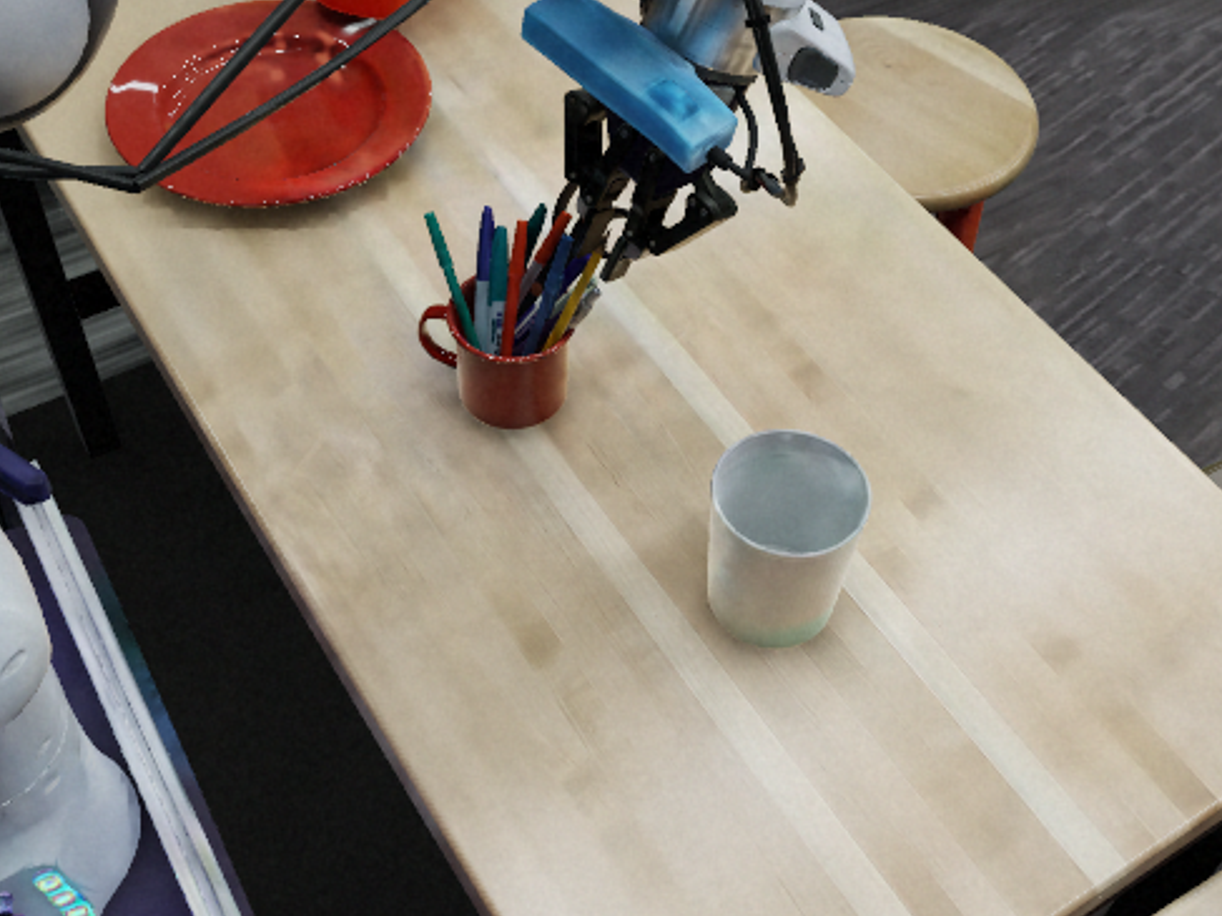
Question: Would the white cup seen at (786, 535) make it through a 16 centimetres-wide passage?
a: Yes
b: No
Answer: a

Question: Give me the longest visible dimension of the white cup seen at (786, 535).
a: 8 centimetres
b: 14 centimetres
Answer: b

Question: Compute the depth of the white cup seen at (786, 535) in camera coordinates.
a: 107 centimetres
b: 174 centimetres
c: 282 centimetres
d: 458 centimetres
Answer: a

